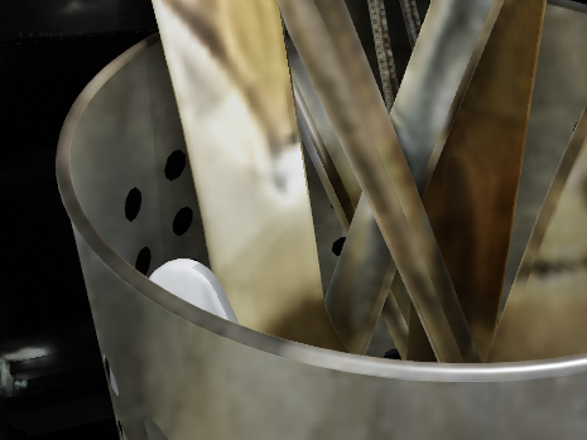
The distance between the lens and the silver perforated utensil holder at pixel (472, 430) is 3.7in.
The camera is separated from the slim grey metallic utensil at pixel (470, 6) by 5.3in.
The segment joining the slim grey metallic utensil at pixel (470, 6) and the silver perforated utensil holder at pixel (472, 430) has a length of 2.9in.
